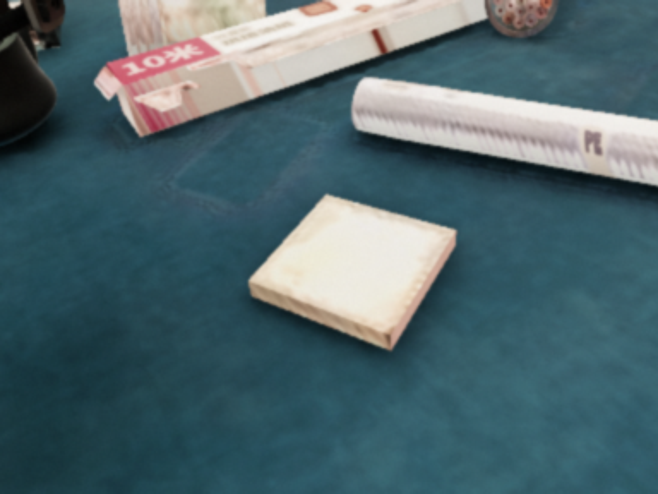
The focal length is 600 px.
distance from the long white box located at (185, 78) to pixel (403, 242) is roughly 21 centimeters
The long white box located at (185, 78) appears at a camera distance of 42 centimeters.
The depth of pixel (127, 223) is 36 centimeters.
The extra depth of pixel (388, 40) over pixel (113, 90) is 9 centimeters.
Straight-line distance, pixel (148, 477) to pixel (388, 40): 38 centimeters.
The distance from the camera to pixel (465, 170) is 37 centimeters.
